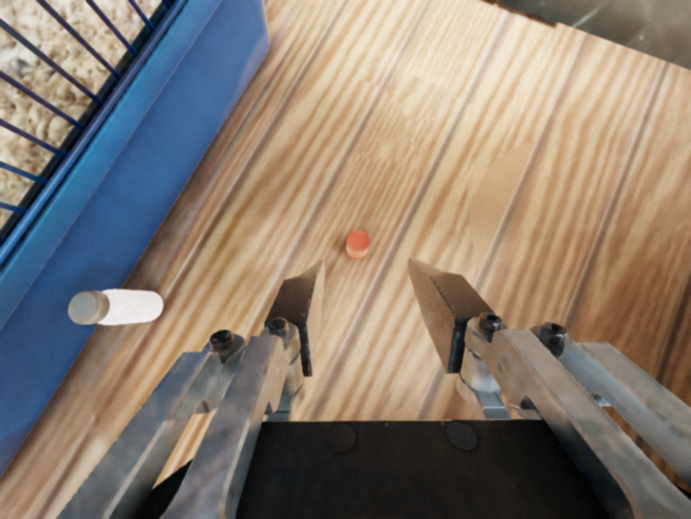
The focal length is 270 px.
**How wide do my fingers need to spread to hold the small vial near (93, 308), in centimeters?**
~2.2 centimeters

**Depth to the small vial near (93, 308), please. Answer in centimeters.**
~15.8 centimeters

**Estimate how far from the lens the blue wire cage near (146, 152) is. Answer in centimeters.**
~17.5 centimeters

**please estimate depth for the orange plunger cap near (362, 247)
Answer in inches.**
~7.4 inches

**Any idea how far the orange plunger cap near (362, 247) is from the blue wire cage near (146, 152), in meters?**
~0.153 meters

